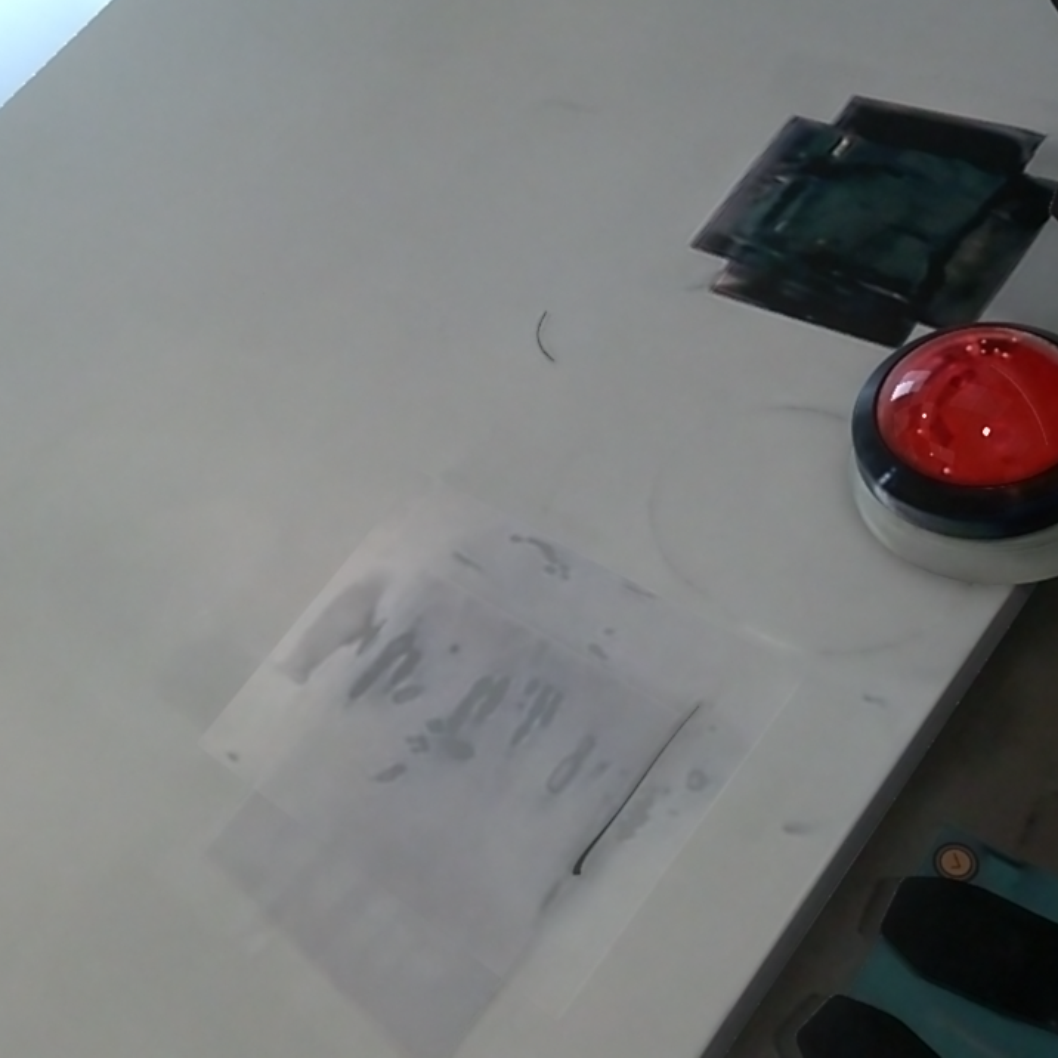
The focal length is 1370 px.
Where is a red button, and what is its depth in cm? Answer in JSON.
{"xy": [978, 503], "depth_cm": 54.2}
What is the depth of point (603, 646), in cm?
61.2
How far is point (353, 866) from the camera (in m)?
0.59
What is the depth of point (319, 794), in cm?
62.2
